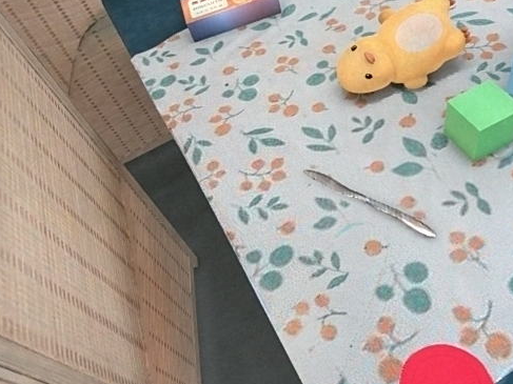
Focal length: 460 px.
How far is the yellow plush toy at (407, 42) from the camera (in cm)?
71.5
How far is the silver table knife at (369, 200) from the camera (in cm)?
69.6
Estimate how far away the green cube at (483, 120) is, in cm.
67.6
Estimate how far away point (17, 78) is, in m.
0.783
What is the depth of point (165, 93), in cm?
93.2
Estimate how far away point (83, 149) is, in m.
0.953
